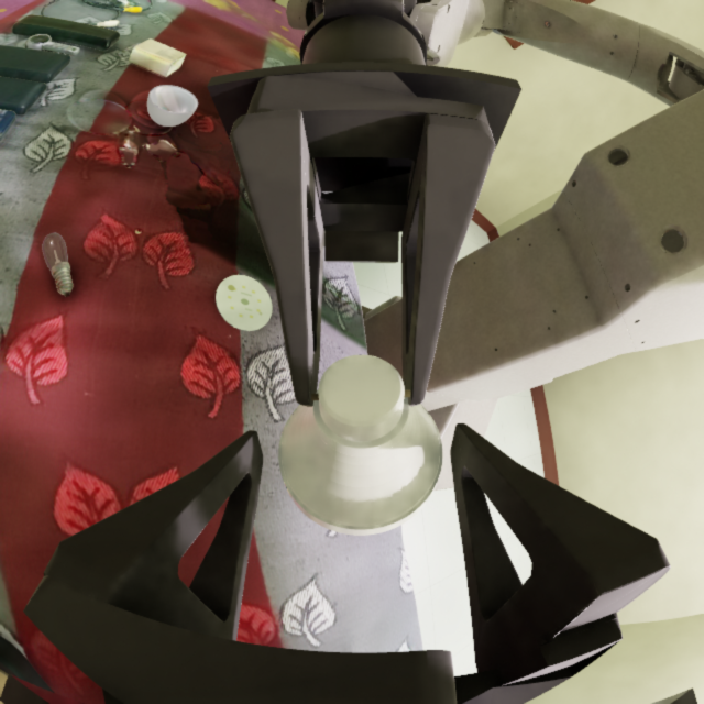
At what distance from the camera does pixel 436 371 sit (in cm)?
48.8

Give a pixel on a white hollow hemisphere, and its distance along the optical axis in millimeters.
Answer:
(182, 100), 294 millimeters

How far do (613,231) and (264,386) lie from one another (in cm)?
37.8

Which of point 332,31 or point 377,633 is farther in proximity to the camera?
point 377,633

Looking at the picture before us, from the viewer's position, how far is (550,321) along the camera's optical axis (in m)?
0.364

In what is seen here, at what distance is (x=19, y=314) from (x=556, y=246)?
1.795ft

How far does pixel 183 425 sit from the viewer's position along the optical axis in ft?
0.751

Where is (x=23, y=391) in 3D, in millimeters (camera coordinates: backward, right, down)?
(-158, -221, 26)

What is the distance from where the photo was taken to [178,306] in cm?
25.6

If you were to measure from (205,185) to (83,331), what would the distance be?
0.198 metres

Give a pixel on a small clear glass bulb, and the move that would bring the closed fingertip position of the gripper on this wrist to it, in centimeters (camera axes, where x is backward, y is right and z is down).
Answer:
[61, 274], offset (-6.9, -21.0, -8.6)

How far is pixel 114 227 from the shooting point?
23.5 cm

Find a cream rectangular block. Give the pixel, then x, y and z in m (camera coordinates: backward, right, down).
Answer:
[164, 64], at (-0.291, -0.243, -0.373)

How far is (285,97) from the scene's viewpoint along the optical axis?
80mm

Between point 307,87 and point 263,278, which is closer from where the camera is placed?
point 307,87

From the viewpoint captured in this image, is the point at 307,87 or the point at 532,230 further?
the point at 532,230

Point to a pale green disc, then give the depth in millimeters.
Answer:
(237,296), 293 millimeters

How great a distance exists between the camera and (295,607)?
0.732 feet

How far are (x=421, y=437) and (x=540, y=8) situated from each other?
2.057ft

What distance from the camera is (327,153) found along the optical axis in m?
0.095

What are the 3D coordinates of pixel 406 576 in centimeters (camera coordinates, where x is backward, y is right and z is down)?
(-30.7, 5.7, 23.6)
